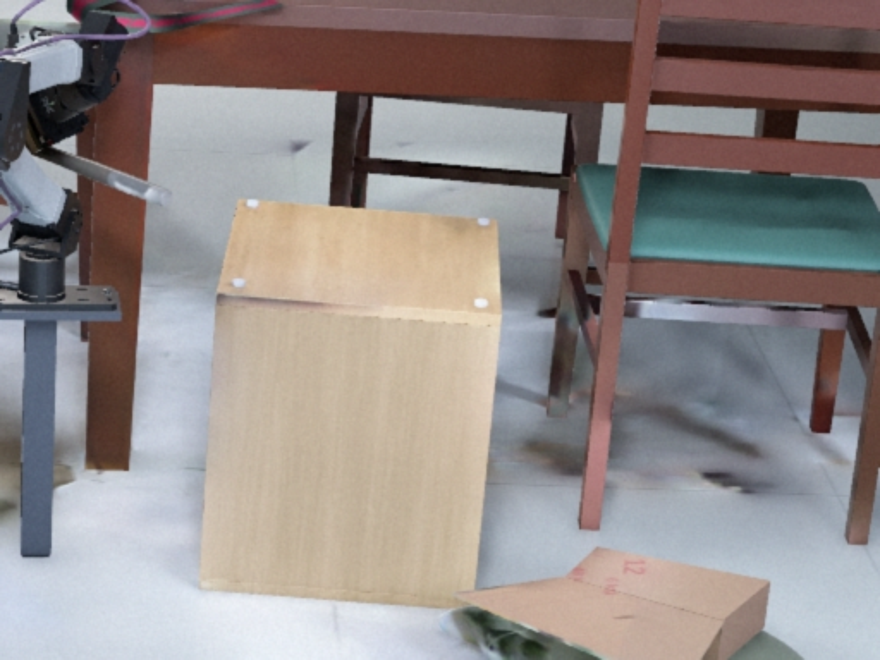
Question: Is the light wooden box seen at 306,409's width under 0.2 m?
(A) Yes
(B) No
Answer: (B) No

Question: What is the real-world size of the light wooden box seen at 306,409 at its longest?
(A) 0.35 m
(B) 0.56 m
Answer: (B) 0.56 m

Question: Give me the depth of the chair seen at 616,215.
(A) 3.67 m
(B) 1.74 m
Answer: (A) 3.67 m

